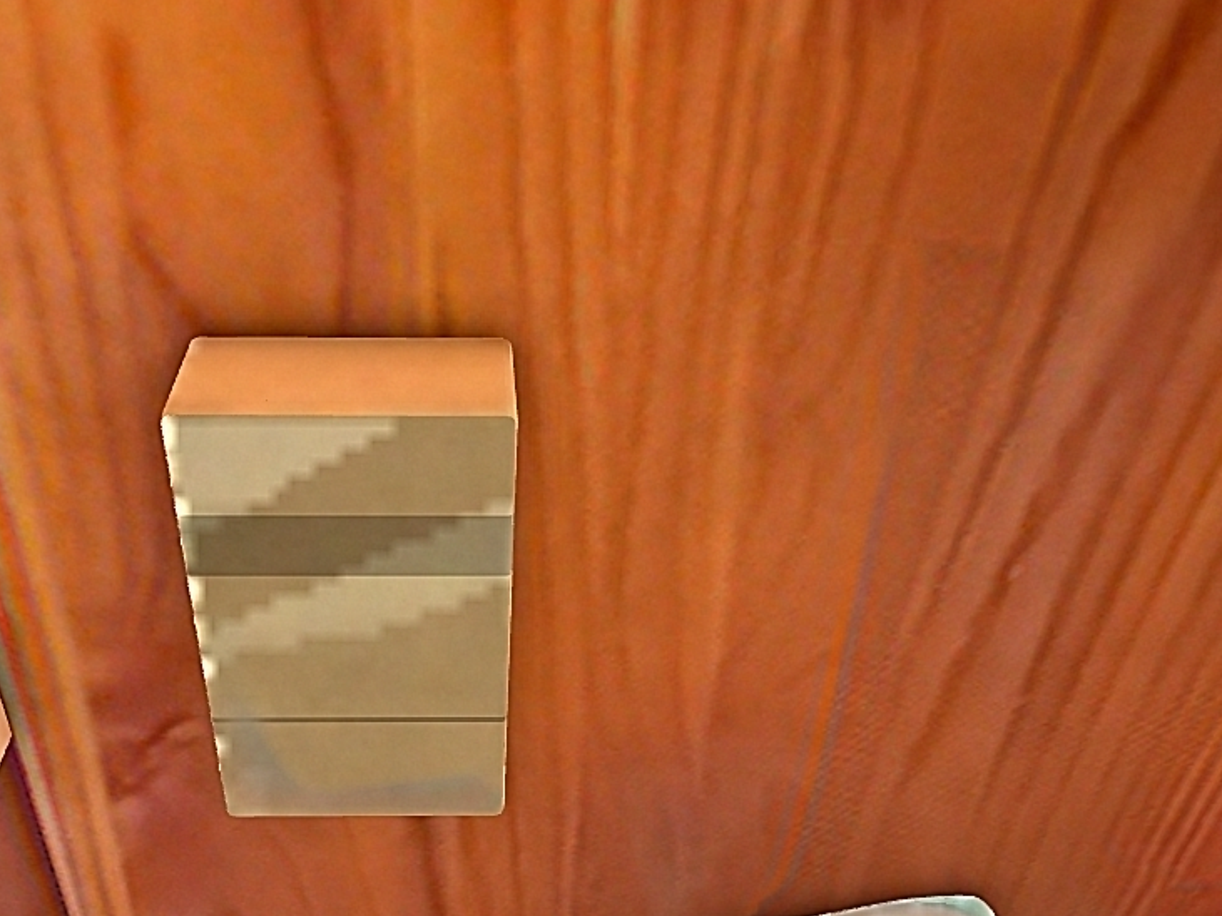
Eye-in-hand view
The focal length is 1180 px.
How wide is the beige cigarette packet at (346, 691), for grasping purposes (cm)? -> Around 5.1 centimeters.
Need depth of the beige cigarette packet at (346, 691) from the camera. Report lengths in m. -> Around 0.201 meters.
